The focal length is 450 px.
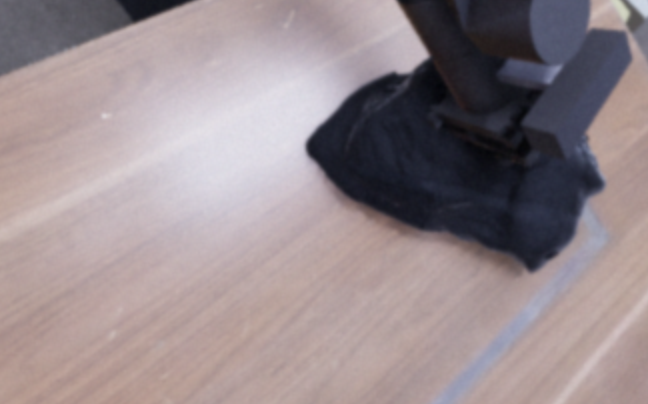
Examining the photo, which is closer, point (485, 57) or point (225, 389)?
point (485, 57)

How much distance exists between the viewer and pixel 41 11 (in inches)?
50.04

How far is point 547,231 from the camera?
1.239ft

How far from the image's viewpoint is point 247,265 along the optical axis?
1.533 ft

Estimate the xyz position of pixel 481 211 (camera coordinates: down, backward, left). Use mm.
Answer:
(8, -397, -148)

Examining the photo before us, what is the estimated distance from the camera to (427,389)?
487mm

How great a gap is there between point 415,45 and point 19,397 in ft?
1.420

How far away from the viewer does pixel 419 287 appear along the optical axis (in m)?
0.483

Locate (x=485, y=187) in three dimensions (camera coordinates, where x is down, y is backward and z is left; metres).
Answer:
(-0.013, -0.382, -0.147)

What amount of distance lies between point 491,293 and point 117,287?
0.343 meters

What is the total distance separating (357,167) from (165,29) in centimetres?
22.1

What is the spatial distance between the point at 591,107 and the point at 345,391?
14.06 inches

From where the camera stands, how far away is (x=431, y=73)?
358 millimetres

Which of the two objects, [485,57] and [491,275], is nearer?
[485,57]

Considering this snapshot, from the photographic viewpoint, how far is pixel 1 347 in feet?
1.492

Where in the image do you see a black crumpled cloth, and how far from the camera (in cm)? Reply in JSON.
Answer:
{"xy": [531, 213], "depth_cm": 37.2}

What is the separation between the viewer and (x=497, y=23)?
206 millimetres
